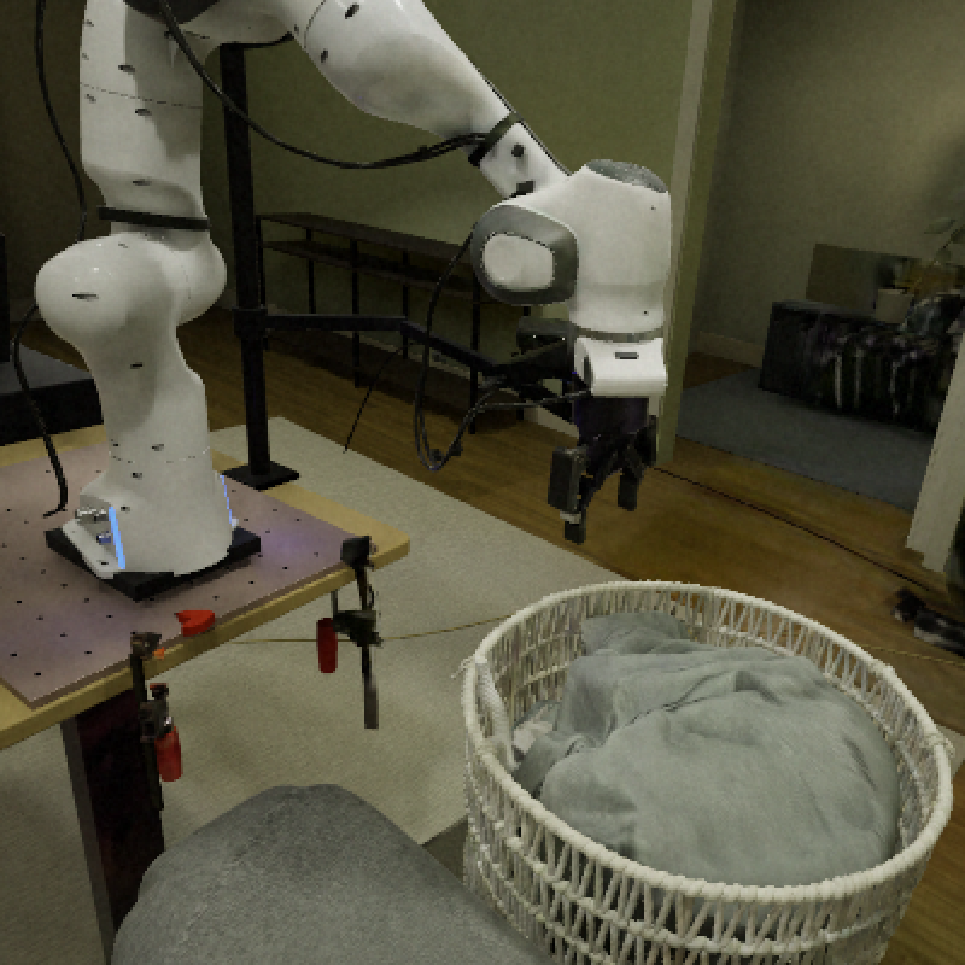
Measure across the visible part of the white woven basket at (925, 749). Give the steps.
Real span ≈ 51.0 cm
Opposite edges: (463, 773), (949, 773)
Span in the image = 949 - 463 = 486 px
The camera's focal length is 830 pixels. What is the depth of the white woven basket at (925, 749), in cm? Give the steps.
Depth = focal length × real span / span in the image = 830 × 51.0 / 486 = 87.1 cm
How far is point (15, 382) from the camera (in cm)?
143.7
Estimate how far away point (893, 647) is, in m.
2.416
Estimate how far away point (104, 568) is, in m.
0.978
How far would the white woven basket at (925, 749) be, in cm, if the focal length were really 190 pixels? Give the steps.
Depth = focal length × real span / span in the image = 190 × 51.0 / 486 = 19.9 cm
